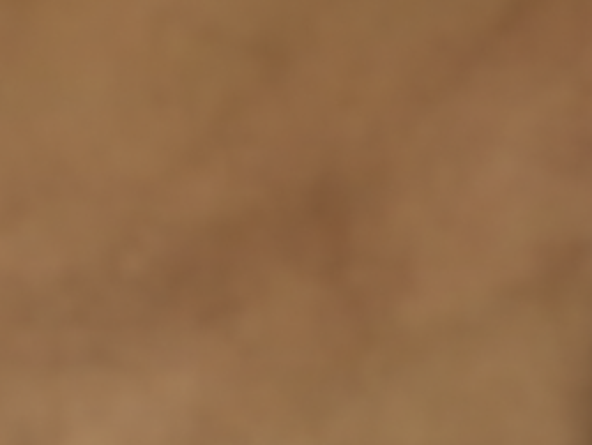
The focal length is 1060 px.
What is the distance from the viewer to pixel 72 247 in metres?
0.07

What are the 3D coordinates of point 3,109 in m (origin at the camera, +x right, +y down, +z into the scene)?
(-0.017, -0.007, 0.062)

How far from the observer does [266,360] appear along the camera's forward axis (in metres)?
0.08

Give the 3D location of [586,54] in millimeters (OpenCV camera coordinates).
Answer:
(18, -11, 69)

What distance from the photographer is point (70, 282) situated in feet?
0.23

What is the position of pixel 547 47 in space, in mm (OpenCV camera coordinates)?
(15, -11, 68)

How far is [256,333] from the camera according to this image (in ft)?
0.26

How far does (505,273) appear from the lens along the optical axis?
3.09 inches

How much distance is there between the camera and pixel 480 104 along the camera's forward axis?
0.227ft

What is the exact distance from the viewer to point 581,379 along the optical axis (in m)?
0.09

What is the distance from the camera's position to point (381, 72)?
2.61 inches

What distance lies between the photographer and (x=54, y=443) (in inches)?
3.22
